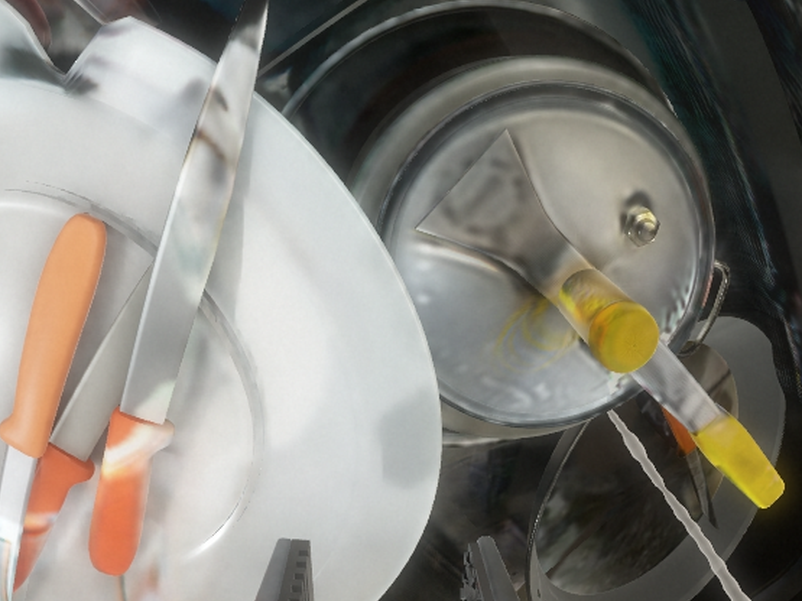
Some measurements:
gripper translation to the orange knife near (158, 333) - left 53 millimeters, up 54 millimeters, forward 19 millimeters
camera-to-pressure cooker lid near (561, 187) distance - 190 millimeters
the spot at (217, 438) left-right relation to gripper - left
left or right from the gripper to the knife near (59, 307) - left
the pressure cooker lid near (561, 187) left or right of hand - right
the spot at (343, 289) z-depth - 124 millimeters
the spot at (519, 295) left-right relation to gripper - right
